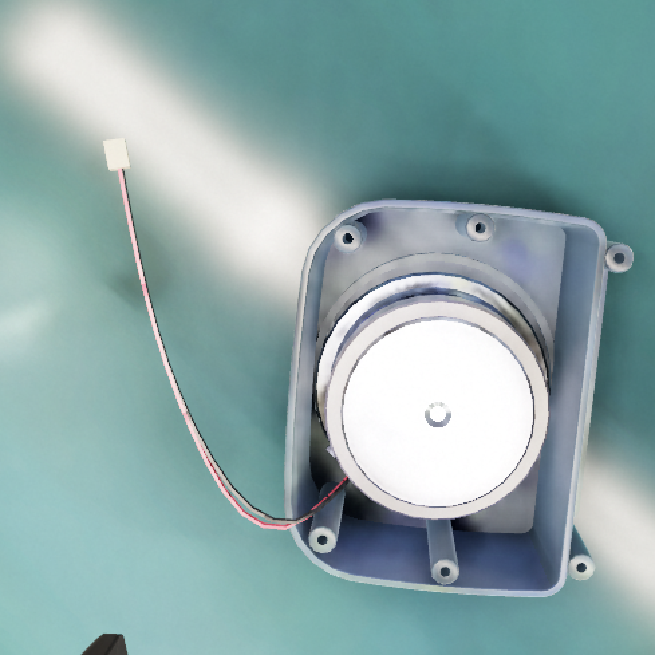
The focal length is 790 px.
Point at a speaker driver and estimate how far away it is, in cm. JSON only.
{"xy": [431, 405], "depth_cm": 15.5}
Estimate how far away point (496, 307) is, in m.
0.175
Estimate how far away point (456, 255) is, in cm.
17.7
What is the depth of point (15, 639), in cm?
20.2
